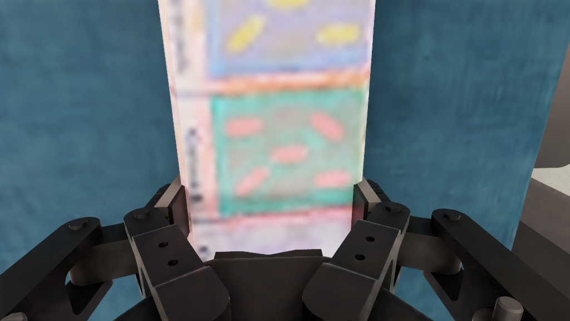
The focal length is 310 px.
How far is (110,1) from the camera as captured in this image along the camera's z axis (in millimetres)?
164

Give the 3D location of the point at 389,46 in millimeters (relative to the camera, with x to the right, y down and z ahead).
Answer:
(59, -64, 176)

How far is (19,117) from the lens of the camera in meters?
0.18

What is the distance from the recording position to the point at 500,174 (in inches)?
8.05

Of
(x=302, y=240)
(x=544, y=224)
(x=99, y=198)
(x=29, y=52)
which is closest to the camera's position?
(x=302, y=240)

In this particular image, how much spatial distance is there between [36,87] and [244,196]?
14.2 cm

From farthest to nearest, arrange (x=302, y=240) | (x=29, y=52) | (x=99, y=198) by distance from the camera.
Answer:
1. (x=99, y=198)
2. (x=29, y=52)
3. (x=302, y=240)

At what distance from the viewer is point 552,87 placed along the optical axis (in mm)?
187

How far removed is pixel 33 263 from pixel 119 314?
180mm

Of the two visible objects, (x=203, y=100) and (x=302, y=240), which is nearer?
(x=203, y=100)

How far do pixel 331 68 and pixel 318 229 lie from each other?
6.9cm

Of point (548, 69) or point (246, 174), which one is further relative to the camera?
point (548, 69)

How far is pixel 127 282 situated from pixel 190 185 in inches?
5.49

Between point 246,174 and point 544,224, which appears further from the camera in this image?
point 544,224

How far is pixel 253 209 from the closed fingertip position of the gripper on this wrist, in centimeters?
2.3

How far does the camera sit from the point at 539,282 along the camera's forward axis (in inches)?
2.98

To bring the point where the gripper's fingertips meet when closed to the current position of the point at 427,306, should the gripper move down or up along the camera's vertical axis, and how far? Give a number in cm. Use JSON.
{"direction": "down", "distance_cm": 9.8}

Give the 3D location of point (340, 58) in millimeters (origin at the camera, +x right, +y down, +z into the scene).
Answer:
(21, -39, 118)

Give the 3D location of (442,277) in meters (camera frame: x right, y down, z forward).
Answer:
(0.053, 0.040, 0.105)

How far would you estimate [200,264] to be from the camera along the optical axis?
0.07 metres

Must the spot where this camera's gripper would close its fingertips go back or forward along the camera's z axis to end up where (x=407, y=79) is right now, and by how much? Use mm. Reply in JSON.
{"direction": "forward", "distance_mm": 26}

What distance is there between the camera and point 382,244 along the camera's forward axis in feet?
0.27

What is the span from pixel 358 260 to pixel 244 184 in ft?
0.22

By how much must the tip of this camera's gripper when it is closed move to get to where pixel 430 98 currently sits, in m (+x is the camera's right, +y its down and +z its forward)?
(0.094, -0.051, 0.030)

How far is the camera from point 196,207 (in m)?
0.13

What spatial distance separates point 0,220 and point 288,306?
22.8 centimetres

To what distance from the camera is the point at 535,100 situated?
0.19m
